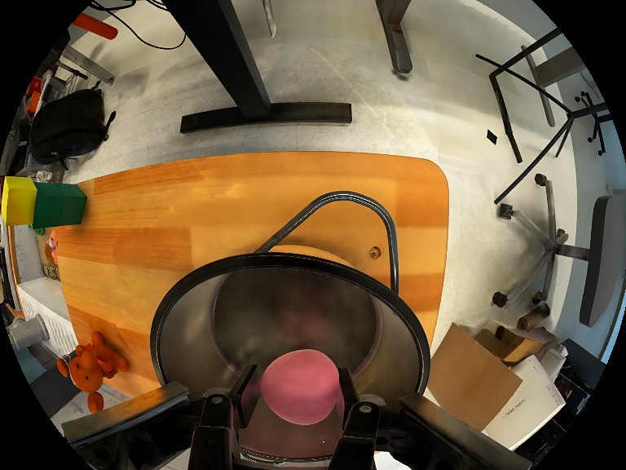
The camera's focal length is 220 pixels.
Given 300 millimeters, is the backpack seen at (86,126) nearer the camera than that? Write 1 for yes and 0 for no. 0
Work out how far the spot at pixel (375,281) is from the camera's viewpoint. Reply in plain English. That's 69 millimeters.
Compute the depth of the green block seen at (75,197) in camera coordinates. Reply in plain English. Depth: 110 millimeters.
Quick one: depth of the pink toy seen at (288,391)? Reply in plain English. Depth: 84 millimeters.
